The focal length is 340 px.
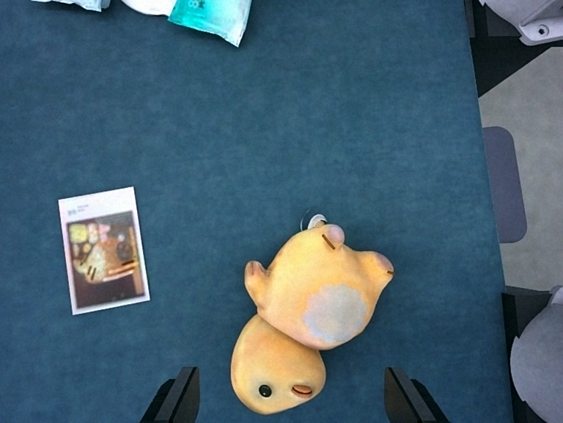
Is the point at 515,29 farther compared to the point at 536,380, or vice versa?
the point at 515,29

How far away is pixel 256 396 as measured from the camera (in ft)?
1.086

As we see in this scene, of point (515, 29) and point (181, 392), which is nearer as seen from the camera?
point (181, 392)

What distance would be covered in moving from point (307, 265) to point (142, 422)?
0.777 ft

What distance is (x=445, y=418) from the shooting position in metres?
0.125

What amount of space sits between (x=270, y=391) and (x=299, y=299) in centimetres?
9.0

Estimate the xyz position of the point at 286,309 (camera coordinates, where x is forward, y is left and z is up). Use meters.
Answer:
(0.334, -0.005, -0.096)

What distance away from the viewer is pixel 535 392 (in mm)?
377

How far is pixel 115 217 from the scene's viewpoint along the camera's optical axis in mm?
419

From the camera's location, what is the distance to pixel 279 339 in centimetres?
33.9

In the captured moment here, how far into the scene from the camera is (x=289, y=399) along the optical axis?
12.75 inches

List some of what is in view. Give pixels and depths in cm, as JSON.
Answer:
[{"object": "yellow plush toy", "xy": [267, 358], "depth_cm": 33.1}]

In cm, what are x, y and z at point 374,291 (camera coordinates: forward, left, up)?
(35.7, -9.9, -8.4)

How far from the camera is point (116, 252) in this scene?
41.4cm

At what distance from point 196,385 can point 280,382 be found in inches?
7.71

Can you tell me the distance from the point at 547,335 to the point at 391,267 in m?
0.196

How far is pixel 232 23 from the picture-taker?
1.376ft

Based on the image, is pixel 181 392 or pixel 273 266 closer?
pixel 181 392
